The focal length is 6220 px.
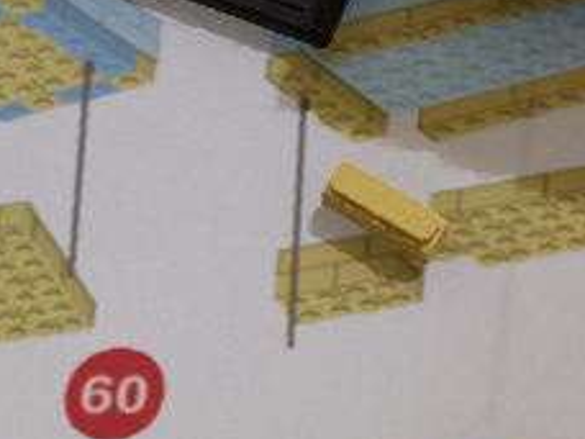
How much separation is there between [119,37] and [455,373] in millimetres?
46

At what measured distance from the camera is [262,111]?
1.916ft

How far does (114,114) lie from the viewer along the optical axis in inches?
23.01

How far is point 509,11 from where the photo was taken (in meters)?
0.587

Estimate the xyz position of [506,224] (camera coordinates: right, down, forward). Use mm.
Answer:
(20, 0, 579)

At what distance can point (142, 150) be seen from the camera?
1.913 ft

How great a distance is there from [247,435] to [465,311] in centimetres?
2.3

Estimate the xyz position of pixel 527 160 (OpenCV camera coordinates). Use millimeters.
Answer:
(22, -6, 582)

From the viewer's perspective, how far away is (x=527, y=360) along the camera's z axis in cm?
57.5

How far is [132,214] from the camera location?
1.906 feet

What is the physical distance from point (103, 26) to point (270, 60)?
0.053ft

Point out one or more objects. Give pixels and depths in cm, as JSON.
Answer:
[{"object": "loose yellow brick", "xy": [398, 229], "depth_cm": 57.5}]

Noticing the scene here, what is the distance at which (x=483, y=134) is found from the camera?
58.3 cm

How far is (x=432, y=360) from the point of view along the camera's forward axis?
1.886 ft

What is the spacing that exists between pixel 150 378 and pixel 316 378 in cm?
1.5
